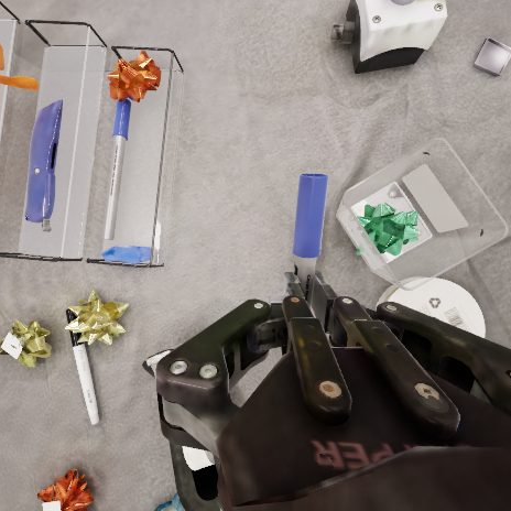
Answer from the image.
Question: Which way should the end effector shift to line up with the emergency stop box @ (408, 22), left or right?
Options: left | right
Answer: right

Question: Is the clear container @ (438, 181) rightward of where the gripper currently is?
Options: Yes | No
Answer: Yes

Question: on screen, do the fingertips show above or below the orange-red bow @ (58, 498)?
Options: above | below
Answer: above

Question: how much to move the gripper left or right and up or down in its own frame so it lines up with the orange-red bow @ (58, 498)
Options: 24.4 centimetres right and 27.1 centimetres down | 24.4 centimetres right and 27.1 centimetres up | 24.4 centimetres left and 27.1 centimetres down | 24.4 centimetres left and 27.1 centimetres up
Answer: 24.4 centimetres left and 27.1 centimetres down

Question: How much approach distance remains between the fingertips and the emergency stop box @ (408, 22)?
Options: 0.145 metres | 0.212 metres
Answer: 0.145 metres

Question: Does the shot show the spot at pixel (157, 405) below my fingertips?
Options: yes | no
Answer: yes

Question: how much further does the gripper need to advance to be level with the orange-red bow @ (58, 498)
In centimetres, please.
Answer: 2.7 centimetres.

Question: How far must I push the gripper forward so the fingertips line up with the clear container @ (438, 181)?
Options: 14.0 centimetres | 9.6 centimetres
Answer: 9.6 centimetres

